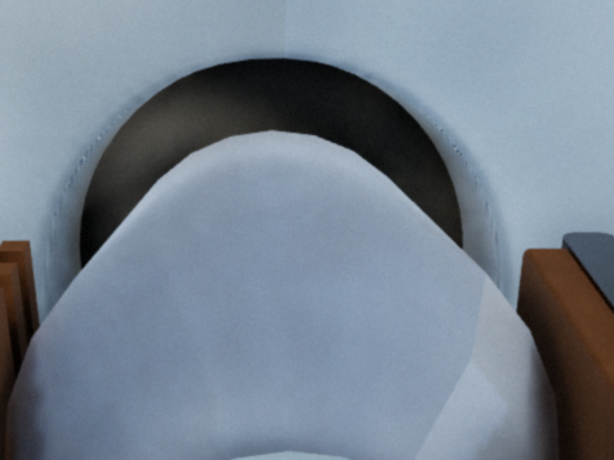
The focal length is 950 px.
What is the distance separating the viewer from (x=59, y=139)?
0.102 m

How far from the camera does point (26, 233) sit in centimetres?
10.4

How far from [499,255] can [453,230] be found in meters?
0.022

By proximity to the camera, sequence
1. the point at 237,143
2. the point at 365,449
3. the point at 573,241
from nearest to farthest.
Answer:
the point at 365,449, the point at 573,241, the point at 237,143

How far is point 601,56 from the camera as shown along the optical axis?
103 mm

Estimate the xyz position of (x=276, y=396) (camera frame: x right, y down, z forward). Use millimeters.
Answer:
(-2, 9, 49)

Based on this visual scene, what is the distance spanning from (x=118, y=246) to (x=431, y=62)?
0.053 meters

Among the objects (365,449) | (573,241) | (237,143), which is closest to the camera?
(365,449)

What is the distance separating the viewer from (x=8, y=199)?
0.338 feet

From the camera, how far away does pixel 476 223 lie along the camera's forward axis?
121 mm

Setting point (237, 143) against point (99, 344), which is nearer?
point (99, 344)

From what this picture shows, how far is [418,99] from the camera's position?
0.104m

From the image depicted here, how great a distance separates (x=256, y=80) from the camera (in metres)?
0.127

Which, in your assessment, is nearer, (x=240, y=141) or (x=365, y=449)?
(x=365, y=449)

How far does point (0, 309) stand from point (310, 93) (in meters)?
0.073

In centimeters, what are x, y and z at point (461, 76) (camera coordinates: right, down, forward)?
(1.6, -1.6, 10.3)

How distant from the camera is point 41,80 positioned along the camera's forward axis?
101 mm

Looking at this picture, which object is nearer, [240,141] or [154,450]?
[154,450]

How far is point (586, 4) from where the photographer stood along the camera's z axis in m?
0.102

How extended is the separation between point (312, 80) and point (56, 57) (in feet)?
0.126

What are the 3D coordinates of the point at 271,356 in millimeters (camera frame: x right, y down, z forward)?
(-2, 7, 50)

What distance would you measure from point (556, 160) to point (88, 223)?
0.205 feet
